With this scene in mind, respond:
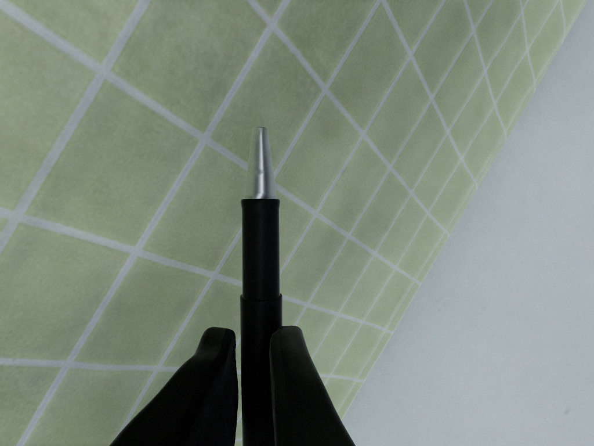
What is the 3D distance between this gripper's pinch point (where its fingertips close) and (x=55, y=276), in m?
0.08

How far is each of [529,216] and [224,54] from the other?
0.28 m

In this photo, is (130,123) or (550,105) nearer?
(130,123)

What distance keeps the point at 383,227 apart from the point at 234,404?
0.19 metres

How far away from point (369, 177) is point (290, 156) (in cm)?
6.5

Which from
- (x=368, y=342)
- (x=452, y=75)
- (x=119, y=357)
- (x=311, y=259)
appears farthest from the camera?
(x=368, y=342)

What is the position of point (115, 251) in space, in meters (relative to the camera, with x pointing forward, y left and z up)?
(0.135, 0.063, -0.010)

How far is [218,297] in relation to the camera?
178mm

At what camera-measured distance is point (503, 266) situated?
0.31m

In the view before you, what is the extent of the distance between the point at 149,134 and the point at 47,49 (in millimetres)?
35

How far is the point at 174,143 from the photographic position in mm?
133

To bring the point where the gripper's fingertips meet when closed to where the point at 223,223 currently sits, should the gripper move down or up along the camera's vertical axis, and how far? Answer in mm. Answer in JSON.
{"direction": "up", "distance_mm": 30}

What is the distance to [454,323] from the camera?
31.4 cm

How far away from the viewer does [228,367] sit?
7.7 cm

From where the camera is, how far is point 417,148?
0.24 m

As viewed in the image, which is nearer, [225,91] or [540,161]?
[225,91]

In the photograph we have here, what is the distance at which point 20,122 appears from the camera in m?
0.10

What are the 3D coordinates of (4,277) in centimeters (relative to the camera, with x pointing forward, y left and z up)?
(11.4, 8.5, -1.6)

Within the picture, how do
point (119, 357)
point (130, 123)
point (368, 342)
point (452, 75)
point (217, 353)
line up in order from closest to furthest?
1. point (217, 353)
2. point (130, 123)
3. point (119, 357)
4. point (452, 75)
5. point (368, 342)

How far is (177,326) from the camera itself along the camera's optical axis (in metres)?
0.17

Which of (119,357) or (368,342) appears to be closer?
(119,357)

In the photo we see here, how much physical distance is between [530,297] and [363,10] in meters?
0.24

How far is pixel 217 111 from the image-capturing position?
0.457 feet

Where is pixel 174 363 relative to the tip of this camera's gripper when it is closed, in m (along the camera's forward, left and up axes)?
(0.090, 0.047, -0.033)

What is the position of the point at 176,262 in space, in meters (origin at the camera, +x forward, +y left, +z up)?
(0.153, 0.047, -0.015)

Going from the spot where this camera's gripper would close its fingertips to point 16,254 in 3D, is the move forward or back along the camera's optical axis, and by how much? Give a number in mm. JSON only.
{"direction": "forward", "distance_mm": 27}
